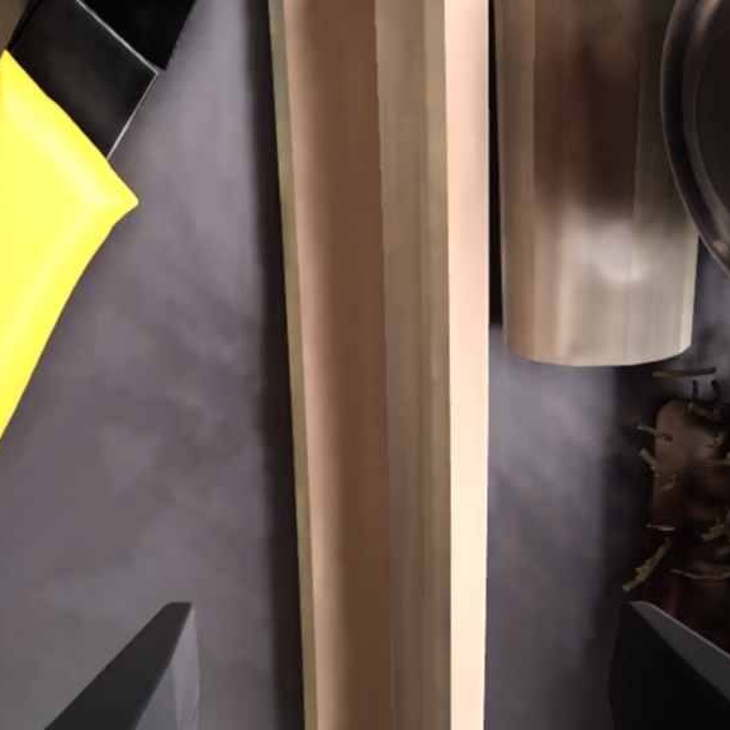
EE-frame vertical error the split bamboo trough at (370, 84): 5.1 centimetres up
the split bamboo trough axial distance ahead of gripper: 7.1 centimetres
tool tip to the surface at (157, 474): 7.2 centimetres
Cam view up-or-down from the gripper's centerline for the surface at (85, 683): down
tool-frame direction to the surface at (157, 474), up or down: down
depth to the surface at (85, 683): 18.3 centimetres
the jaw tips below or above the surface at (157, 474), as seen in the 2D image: below
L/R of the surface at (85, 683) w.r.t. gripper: left
